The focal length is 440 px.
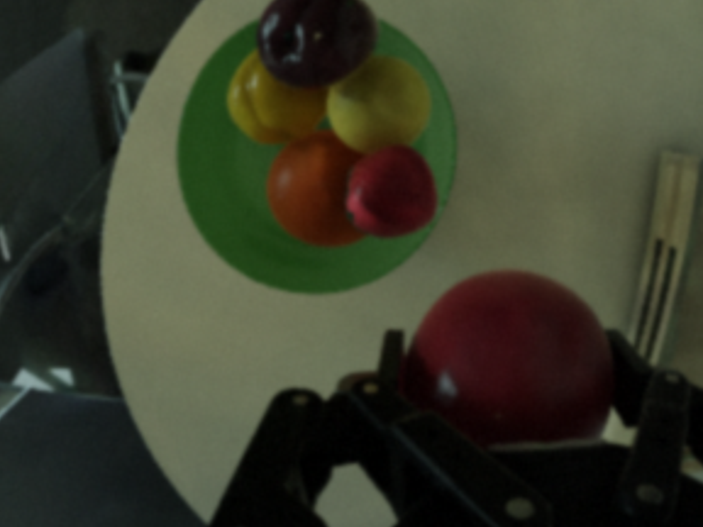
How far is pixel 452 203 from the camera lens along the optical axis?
0.30 metres

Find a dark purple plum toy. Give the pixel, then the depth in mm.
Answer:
[325, 40], 163 mm

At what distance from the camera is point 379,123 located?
0.20m

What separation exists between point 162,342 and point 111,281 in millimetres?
72

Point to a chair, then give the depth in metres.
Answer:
(45, 103), 0.782 metres

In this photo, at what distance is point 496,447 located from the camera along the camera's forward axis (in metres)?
0.09

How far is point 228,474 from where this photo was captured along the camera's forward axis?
41.4 centimetres

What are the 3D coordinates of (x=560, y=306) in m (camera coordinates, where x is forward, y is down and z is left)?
(0.127, 0.013, -0.065)

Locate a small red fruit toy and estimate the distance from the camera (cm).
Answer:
[377, 203], 19.9 cm

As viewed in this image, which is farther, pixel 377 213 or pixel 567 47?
pixel 567 47

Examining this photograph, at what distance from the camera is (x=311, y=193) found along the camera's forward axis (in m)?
0.23

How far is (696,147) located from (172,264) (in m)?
0.43

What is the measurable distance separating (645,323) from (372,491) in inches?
11.79

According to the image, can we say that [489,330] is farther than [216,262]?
No

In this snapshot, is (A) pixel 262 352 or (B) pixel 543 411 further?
(A) pixel 262 352

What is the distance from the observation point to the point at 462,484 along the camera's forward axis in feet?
0.24

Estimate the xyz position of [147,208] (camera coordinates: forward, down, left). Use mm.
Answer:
(336, -46, 167)

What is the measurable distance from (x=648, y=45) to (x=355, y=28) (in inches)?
9.25

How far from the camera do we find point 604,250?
0.973 ft

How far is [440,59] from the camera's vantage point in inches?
10.83
